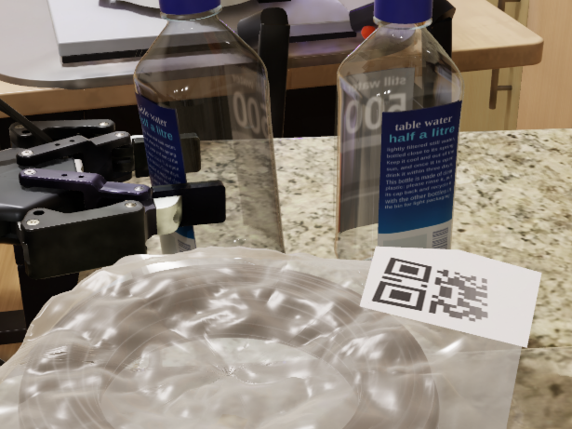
<question>Judging by depth only, is the water bottle @ x=378, y=186 nearer to the viewer than the surface at x=72, y=16?</question>
<answer>Yes</answer>
<question>Please tell me the depth of the surface at x=40, y=161 as seen from the camera.</question>
<answer>0.572 m</answer>
<question>how far the water bottle @ x=378, y=186 from the surface at x=462, y=261</question>
<answer>0.221 m</answer>
<question>Which object, the surface at x=498, y=217 or the surface at x=489, y=116, has more distance to the camera?</question>
<answer>The surface at x=489, y=116</answer>
<question>The surface at x=281, y=4 — depth?</question>
<answer>1.064 m</answer>
<question>Need depth of the surface at x=462, y=261 from the camera.</question>
<answer>0.374 m</answer>
<question>What's the camera's distance to the surface at x=437, y=300?</question>
<answer>0.351 m</answer>
